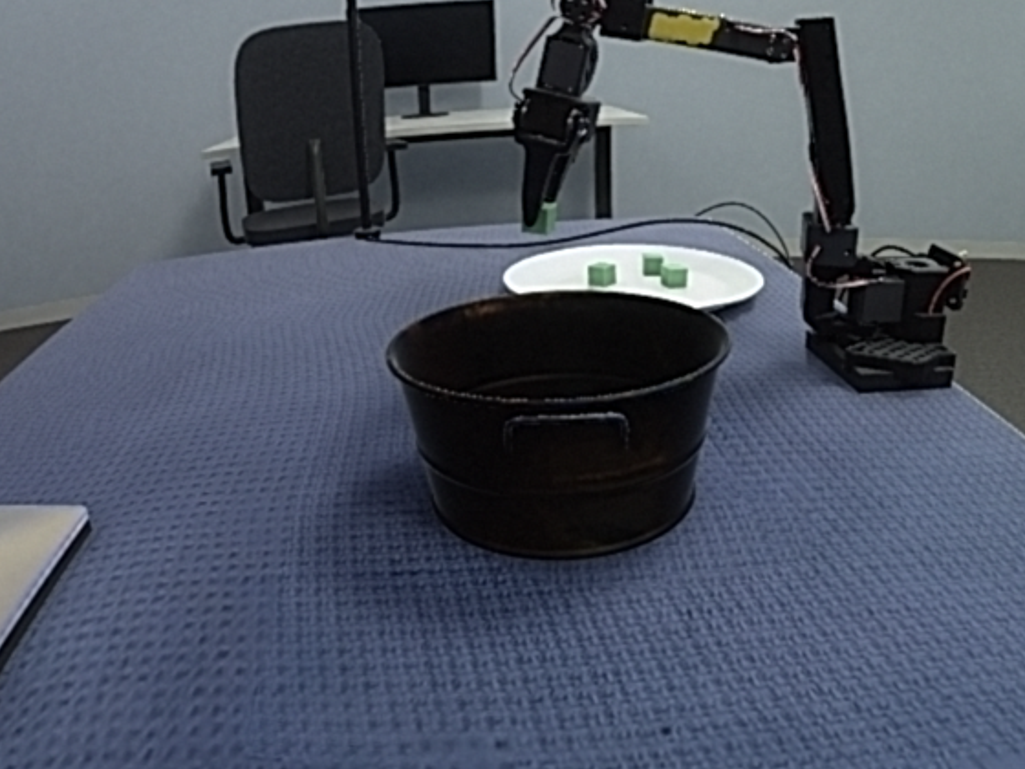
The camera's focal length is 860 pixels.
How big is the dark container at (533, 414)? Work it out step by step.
True size ≈ 14.0 cm
Edge pixels: (411, 424), (706, 424)
Size in pixels = 706 − 411 = 295 px
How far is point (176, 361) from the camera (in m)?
0.68
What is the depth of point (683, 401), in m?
0.38
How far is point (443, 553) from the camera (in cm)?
41.4
